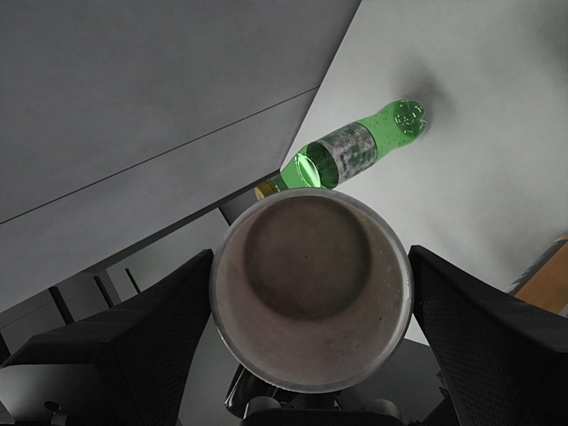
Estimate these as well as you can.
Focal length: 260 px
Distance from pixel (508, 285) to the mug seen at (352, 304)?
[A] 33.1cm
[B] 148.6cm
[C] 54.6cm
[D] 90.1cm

A

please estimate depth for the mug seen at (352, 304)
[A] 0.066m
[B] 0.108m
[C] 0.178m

C

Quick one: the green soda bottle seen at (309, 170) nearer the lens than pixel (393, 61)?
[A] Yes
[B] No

A

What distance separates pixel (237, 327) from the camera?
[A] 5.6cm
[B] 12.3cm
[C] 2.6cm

B

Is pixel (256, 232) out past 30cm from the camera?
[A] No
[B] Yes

A

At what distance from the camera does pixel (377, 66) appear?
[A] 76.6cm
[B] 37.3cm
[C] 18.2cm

B

